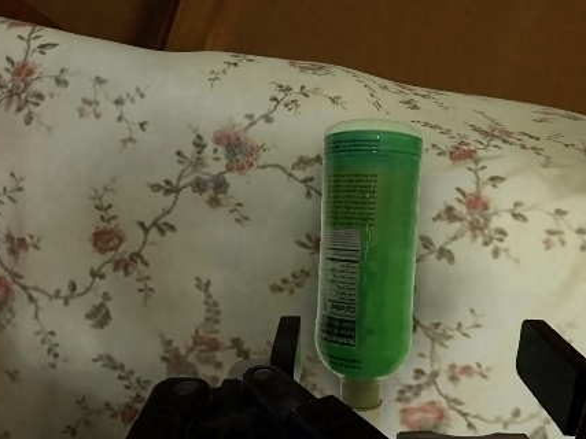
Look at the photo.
(1) State the distance between the gripper fingertips and the green bottle near <367, 331>. Measure in centimeters.
Solution: 10.5 cm.
(2) Calculate the end-effector-frame translation, excluding approach, that aligns the gripper with the surface at <150, 155>. Measure in centimeters.
Solution: Left 16.1 cm, then up 5.3 cm.
(3) From the fingertips, how far forward (along the gripper axis) is the surface at <531, 109> in centimeters?
Solution: 33.7 cm.
(4) Lining up with the surface at <531, 109> — what's the left/right and up/down move for the gripper in centimeters?
Solution: Right 18.4 cm, then up 8.9 cm.
